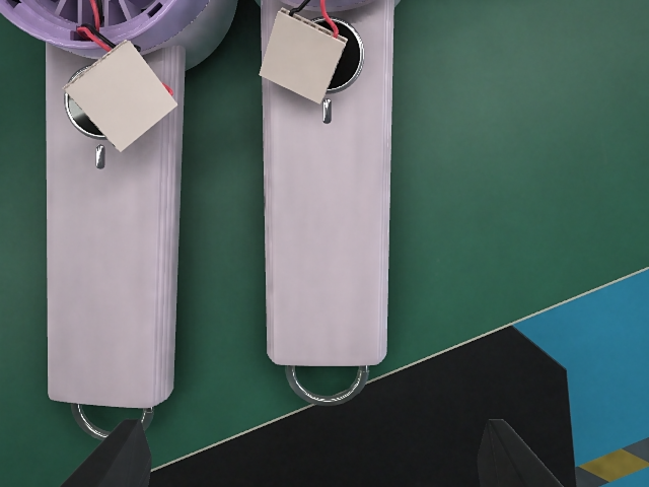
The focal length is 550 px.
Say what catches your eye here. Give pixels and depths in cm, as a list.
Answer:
- handheld fan [307,316]: 18.0 cm

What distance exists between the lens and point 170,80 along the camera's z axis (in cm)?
17.1

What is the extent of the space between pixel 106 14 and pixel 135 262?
7.4 centimetres

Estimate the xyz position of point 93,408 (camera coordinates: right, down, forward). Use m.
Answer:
(-0.088, 0.063, 0.210)

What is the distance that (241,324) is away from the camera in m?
0.208

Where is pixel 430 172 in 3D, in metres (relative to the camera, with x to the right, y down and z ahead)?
(0.039, -0.026, 0.205)

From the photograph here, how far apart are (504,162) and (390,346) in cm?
8.1

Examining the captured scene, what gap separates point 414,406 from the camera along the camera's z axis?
0.662 m

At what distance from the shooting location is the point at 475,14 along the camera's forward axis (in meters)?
0.203

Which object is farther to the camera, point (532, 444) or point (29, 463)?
point (532, 444)

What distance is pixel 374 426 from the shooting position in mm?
663

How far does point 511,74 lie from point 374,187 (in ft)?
0.248

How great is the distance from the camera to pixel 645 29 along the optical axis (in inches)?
7.96

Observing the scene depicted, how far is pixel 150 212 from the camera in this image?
174 millimetres

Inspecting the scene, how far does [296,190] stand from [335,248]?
2.2cm

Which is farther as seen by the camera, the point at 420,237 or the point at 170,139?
the point at 420,237

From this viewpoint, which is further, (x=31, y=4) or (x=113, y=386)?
(x=113, y=386)

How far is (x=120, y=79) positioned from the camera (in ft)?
0.451
